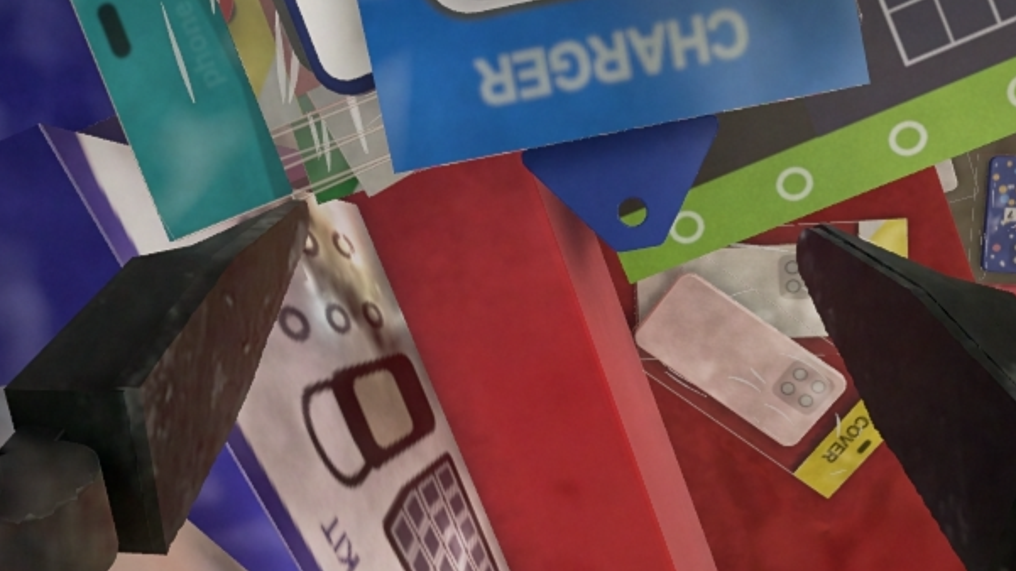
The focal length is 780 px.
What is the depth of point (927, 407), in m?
0.089
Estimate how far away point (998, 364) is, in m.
0.080
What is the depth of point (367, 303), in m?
0.380
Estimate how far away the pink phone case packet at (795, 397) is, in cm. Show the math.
Physical size ≈ 21.5 cm
Endpoints: (655, 300), (872, 450)
Size in pixels = √((872 − 655)² + (450 − 300)²) = 264 px
Depth = focal length × physical size / size in pixels = 780 × 21.5 / 264 = 63.5 cm
